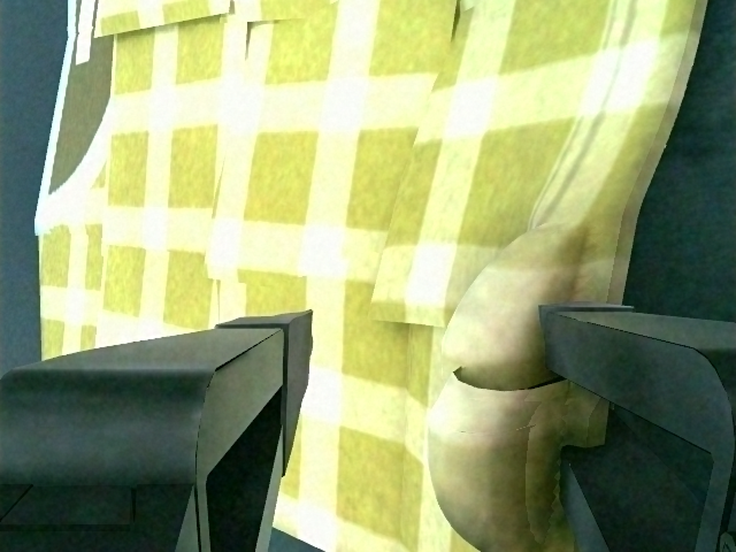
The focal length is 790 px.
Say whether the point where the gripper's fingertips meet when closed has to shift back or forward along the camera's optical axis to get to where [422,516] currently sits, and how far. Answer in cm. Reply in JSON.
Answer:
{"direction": "forward", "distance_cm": 3.9}

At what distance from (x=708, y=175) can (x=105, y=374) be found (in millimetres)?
132

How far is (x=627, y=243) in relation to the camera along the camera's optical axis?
132mm

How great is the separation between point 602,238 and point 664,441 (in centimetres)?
5.6

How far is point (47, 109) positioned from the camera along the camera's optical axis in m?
0.372

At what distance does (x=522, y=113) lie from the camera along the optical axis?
0.561ft

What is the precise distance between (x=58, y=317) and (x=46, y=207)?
1.96 inches

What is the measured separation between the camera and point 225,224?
0.240m

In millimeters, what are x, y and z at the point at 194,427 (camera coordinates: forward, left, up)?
(72, 16, -14)

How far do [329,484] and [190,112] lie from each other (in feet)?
0.420

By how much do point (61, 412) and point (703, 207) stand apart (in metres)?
0.135

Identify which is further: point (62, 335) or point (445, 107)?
point (62, 335)

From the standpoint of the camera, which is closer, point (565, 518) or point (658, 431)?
point (565, 518)

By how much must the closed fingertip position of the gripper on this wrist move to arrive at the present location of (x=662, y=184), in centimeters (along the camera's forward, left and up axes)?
(1.8, -5.7, 2.6)

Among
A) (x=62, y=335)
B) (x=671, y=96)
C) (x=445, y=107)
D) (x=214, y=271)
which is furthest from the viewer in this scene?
(x=62, y=335)

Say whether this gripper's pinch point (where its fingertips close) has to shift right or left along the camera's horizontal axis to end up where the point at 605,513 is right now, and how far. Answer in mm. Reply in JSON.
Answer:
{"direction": "right", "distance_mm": 27}

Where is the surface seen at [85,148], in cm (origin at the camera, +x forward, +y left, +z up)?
(32.4, 11.6, 5.2)

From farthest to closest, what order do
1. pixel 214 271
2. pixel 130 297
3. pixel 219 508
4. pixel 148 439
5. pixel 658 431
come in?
pixel 130 297
pixel 214 271
pixel 658 431
pixel 219 508
pixel 148 439

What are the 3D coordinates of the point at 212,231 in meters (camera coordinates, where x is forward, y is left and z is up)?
(0.245, 0.048, 0.014)

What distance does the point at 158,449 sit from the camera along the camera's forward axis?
7.1cm

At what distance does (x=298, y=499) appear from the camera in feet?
0.735

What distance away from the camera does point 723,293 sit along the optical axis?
0.158m

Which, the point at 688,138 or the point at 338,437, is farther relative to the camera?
the point at 338,437

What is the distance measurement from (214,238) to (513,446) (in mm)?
151

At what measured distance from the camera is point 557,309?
12.2 cm

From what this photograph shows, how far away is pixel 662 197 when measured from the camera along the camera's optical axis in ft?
0.552

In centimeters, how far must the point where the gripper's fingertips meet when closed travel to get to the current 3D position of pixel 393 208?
5.4
